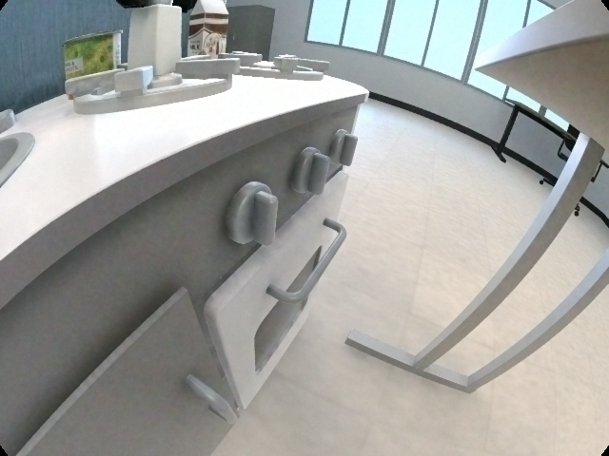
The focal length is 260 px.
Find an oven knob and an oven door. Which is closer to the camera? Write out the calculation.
Oven knob: at (248, 204), depth ~ 13.2 cm
Oven door: at (284, 299), depth ~ 19.8 cm
Comparison: 13.2 < 19.8
Closer: oven knob
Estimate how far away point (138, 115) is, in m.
0.106
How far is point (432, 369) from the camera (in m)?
0.478
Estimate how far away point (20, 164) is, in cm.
5.9
